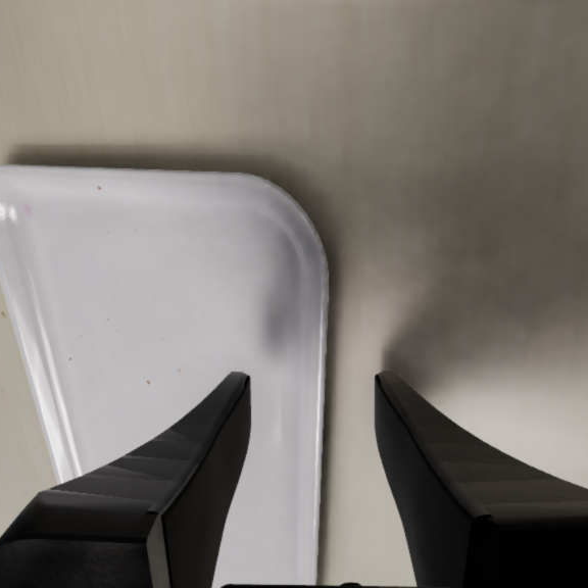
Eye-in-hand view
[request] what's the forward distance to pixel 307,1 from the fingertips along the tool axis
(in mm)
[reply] 19
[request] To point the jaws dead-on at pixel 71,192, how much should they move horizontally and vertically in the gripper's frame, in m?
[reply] left 0.104 and up 0.061
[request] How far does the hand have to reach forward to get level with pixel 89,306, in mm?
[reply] 69
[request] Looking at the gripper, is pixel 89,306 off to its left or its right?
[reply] left
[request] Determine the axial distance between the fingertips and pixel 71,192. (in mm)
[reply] 60
